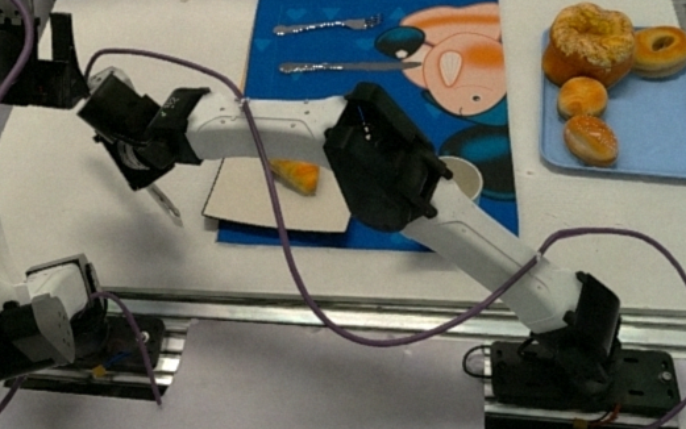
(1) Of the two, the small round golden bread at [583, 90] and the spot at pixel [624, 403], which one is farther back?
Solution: the small round golden bread at [583, 90]
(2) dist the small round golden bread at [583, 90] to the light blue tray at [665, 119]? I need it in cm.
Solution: approximately 12.6 cm
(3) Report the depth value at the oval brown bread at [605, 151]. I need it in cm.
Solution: approximately 117.1 cm
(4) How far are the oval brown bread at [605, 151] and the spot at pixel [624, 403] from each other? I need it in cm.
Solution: approximately 37.2 cm
